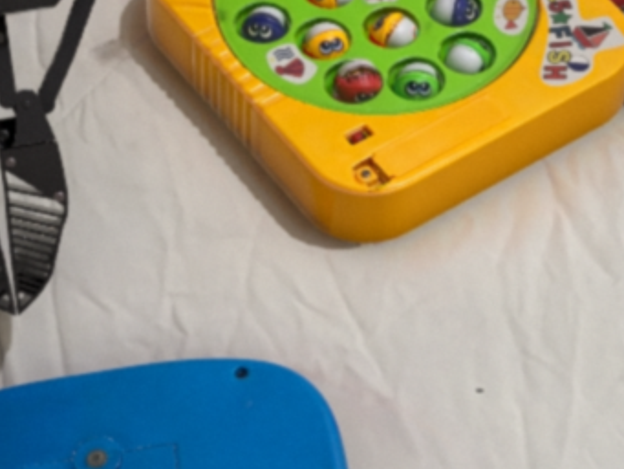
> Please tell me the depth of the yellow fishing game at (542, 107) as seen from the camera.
~34 inches.
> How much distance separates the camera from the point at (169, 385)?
~31 inches.
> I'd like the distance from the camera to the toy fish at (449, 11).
~36 inches.
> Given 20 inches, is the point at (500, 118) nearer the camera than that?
No.
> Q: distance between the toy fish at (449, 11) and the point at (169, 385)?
~9 inches.
